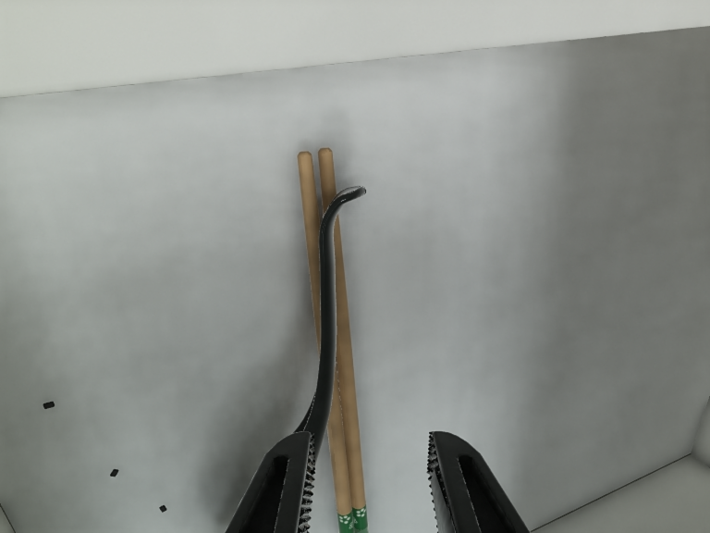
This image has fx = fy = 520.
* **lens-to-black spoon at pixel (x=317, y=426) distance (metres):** 0.171
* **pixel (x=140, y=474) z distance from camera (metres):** 0.187
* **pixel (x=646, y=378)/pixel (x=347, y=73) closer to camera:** pixel (x=347, y=73)
